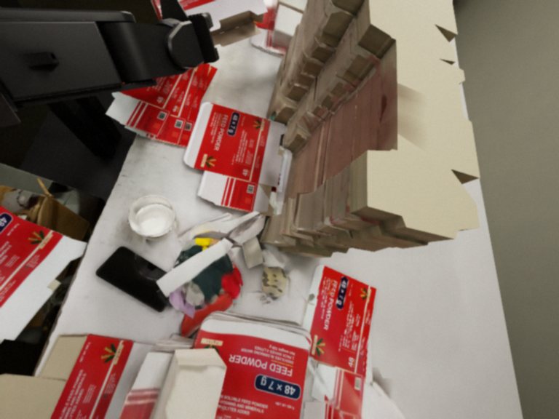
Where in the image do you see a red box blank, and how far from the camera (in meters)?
(244, 183), 0.642 meters

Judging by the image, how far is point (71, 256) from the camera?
20.64 inches

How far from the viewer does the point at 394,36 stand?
1.260 feet

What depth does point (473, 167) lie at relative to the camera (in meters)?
0.344

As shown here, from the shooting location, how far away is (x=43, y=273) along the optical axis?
0.501 metres

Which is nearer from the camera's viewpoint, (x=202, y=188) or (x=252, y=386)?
(x=252, y=386)

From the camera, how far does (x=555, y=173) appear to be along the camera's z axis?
1.334 metres

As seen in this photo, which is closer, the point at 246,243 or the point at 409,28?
the point at 409,28

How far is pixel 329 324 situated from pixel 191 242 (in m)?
0.424

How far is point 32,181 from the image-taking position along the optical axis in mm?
722

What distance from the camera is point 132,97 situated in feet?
2.079

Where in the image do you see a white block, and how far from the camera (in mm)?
(195, 388), 347 mm

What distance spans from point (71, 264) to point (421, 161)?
36.86 inches

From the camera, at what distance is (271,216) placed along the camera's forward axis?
0.632m

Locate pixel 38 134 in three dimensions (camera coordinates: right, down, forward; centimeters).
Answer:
(-116.7, -36.5, 111.1)

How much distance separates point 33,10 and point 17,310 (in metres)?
0.565

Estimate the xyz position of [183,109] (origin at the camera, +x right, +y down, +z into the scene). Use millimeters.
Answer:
(-279, -292, 669)

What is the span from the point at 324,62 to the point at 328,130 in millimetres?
155
